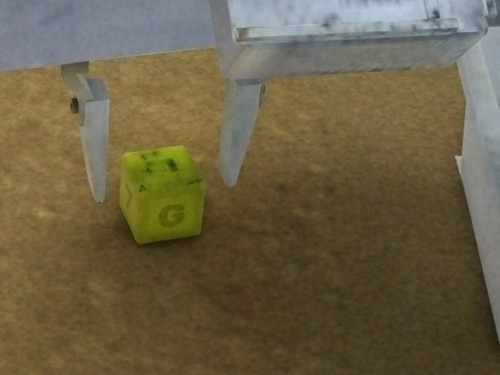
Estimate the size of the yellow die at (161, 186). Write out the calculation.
Actual size ≈ 4.9 cm
Opposite edges: (156, 149), (168, 239)
Apparent size = sqrt((168 - 156)^2 + (239 - 149)^2) = 91 px
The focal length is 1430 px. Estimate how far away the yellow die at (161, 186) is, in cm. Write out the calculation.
Depth = focal length * actual size / apparent size = 1430 * 4.9 / 91 = 77.0 cm
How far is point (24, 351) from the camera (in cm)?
69.2
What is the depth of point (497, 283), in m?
0.713
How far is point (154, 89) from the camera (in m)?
0.882
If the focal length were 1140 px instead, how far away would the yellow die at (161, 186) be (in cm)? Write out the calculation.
Depth = focal length * actual size / apparent size = 1140 * 4.9 / 91 = 61.4 cm
